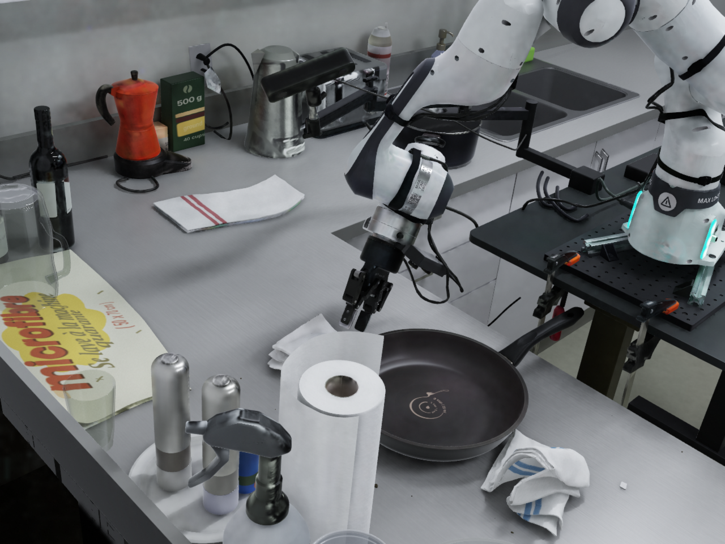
the white blue striped cloth near (x=547, y=479) distance from lens (meters):
1.23
measured depth of the green coffee package near (x=189, y=125) (meters):
2.22
the white red striped cloth near (x=256, y=199) depth estimate (meters):
2.01
d(the white red striped cloth near (x=256, y=199), the green coffee package near (x=189, y=125)) (meters):
0.36
the steel grinder near (x=169, y=407) depth estimate (meters):
1.14
true distance the white blue striped cloth near (x=547, y=479) to the steel grinder near (x=169, y=407) (meters):
0.55
point (x=675, y=233)-to-point (x=86, y=147) depth gap (meters):
0.60
